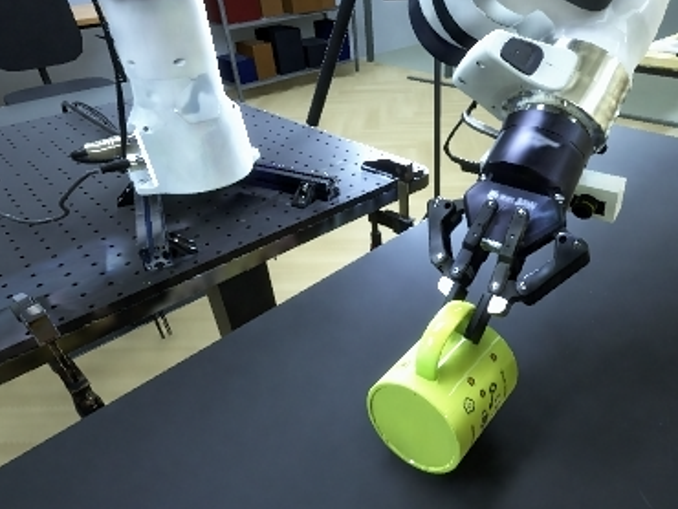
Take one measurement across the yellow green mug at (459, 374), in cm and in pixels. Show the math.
True size ≈ 12.4 cm
Endpoints: (393, 450), (496, 333)
Size in the image = √((496 − 393)² + (450 − 333)²) = 156 px
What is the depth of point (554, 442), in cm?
40.8
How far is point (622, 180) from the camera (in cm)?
42.2
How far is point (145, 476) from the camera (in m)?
0.395
